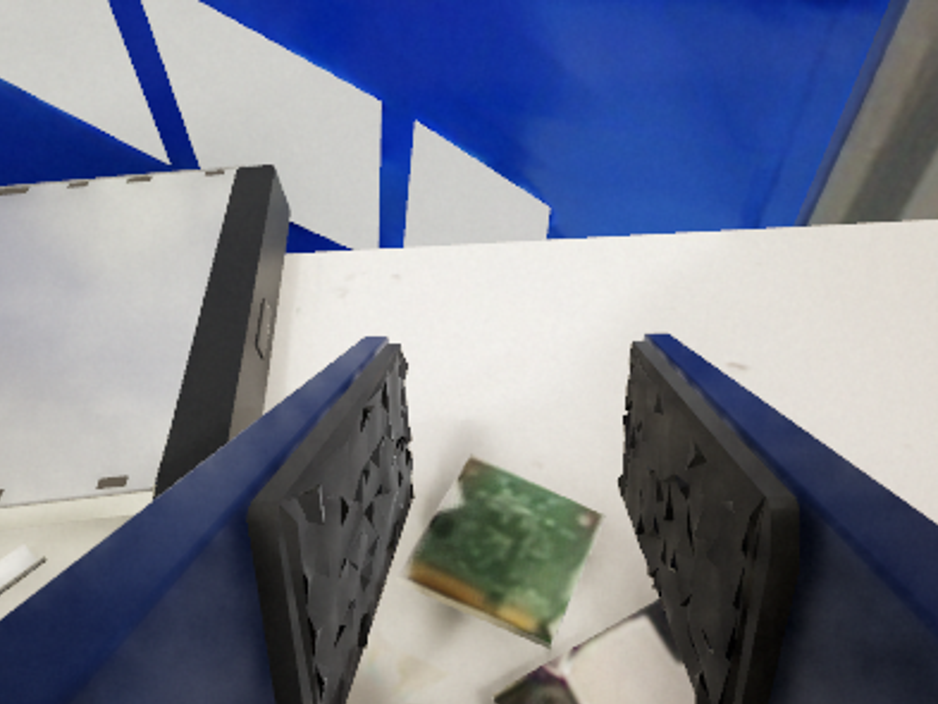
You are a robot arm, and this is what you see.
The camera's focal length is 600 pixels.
What does the small green wifi card measure across in mm? roughly 28 mm
